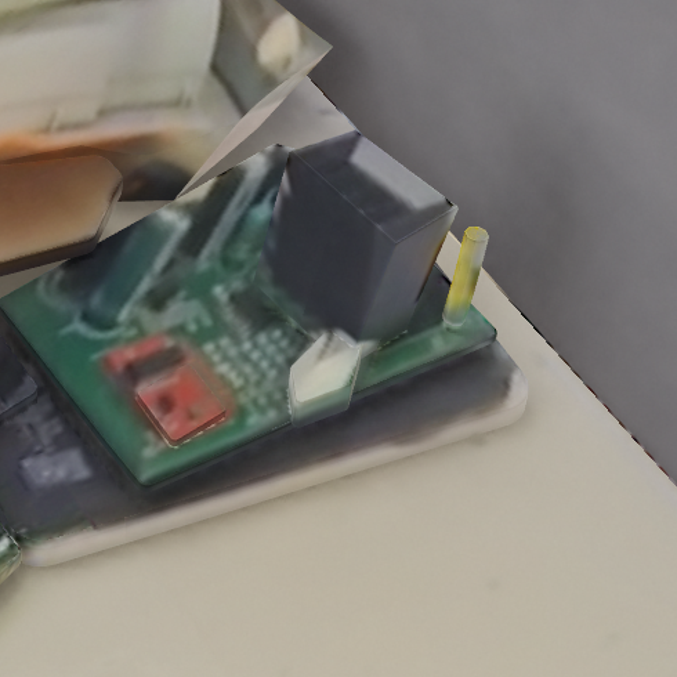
true distance point (x=7, y=431) to the green circuit board at (x=282, y=283) = 5.0 cm
the green circuit board at (x=282, y=283) distance from viewpoint = 33.2 cm
point (x=239, y=344) range from camera = 33.3 cm
point (x=239, y=344) / point (x=177, y=192) distance = 4.9 cm
point (x=25, y=112) to point (x=484, y=75) dist = 8.3 cm
